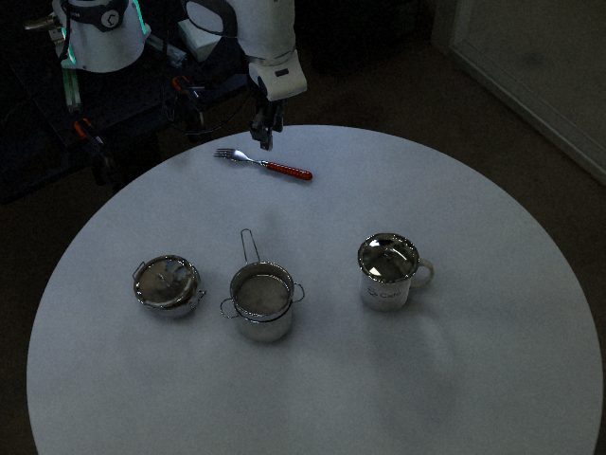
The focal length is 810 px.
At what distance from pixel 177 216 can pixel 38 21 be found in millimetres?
461

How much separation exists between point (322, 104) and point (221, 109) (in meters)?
0.330

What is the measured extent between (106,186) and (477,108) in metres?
1.209

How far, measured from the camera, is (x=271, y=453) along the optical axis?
1189mm

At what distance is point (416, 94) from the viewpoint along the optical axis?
2.692 m

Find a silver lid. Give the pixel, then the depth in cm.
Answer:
(162, 286), 130.2 cm

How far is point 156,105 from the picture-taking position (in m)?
1.541

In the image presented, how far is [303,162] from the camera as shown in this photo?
5.010 feet

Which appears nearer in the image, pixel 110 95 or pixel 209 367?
pixel 209 367

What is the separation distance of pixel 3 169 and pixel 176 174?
1.009 ft

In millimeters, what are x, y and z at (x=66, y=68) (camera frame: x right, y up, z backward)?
(-457, 307, -1573)

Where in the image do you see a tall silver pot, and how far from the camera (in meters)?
(258, 327), 1.258 meters

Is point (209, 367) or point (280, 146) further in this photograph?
point (280, 146)

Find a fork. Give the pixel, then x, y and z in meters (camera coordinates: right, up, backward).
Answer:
(233, 155), at (-0.130, 0.134, -1.520)

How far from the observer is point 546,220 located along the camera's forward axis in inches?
93.77

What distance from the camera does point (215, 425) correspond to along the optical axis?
1.215 meters

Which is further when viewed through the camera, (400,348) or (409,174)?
(409,174)

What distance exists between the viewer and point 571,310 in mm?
1340

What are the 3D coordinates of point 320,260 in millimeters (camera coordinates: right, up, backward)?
(30, -56, -1395)

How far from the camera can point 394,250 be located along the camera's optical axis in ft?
4.198
